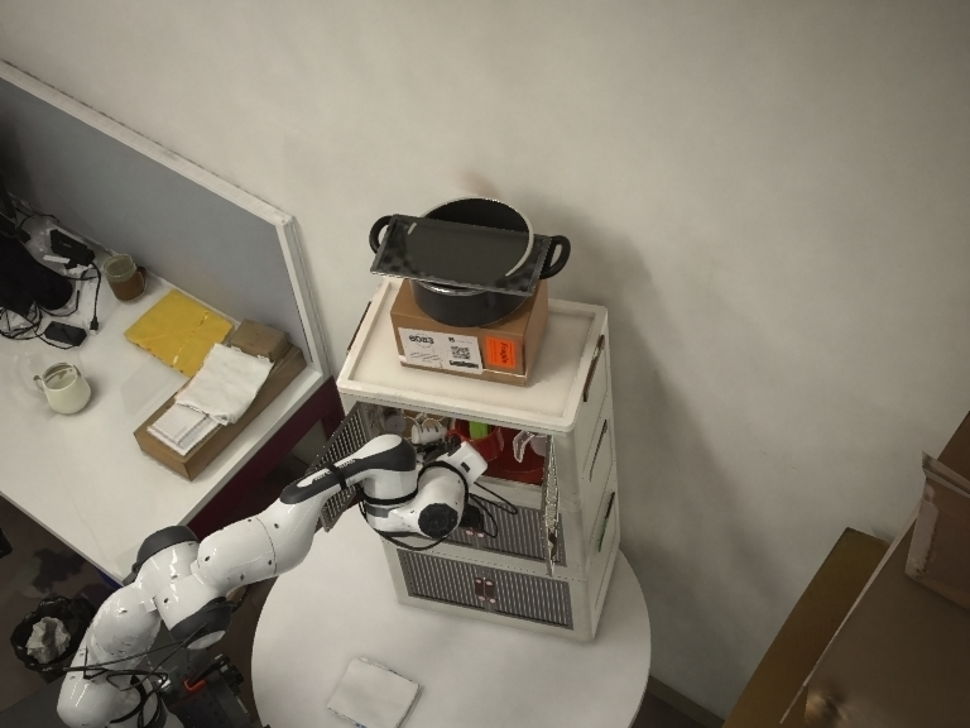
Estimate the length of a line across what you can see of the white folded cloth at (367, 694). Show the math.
True size ≈ 17.6 cm
Edge pixels: (341, 681), (410, 715)
Size in pixels = √((410 - 341)² + (715 - 681)²) = 77 px
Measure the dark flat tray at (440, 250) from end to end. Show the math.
True size ≈ 29.9 cm
Edge pixels: (381, 243), (541, 267)
Size in pixels = √((541 - 381)² + (267 - 243)²) = 162 px
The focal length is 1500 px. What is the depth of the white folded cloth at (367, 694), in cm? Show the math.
Distance = focal length × true size / size in pixels = 1500 × 17.6 / 77 = 342.9 cm
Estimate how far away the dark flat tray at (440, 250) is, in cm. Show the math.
Distance = focal length × true size / size in pixels = 1500 × 29.9 / 162 = 276.9 cm
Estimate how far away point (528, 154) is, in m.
2.799
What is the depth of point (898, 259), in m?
2.366
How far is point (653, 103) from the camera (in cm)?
248.2
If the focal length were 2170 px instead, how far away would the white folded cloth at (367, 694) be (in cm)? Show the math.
Distance = focal length × true size / size in pixels = 2170 × 17.6 / 77 = 496.0 cm
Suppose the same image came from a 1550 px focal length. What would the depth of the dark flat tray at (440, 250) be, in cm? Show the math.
Distance = focal length × true size / size in pixels = 1550 × 29.9 / 162 = 286.1 cm
